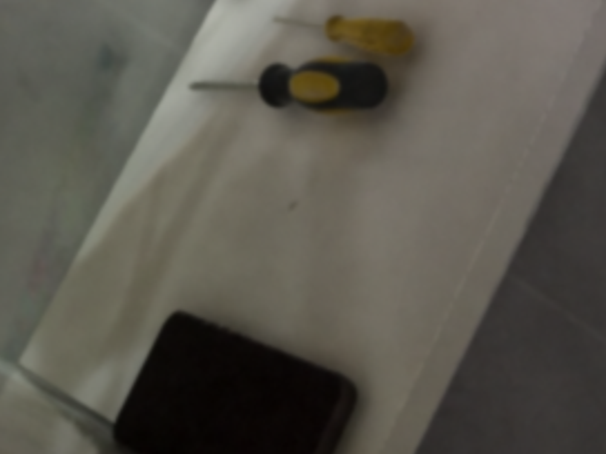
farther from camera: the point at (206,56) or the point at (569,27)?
The point at (206,56)
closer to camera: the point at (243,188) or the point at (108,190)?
The point at (243,188)
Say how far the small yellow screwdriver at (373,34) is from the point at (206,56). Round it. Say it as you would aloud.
Nineteen centimetres
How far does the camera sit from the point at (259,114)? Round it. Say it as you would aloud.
Seventy-nine centimetres
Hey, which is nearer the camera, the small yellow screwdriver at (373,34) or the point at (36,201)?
The small yellow screwdriver at (373,34)
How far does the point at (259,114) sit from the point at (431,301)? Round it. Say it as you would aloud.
Twenty-two centimetres
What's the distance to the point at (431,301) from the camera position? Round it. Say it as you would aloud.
Sixty-one centimetres
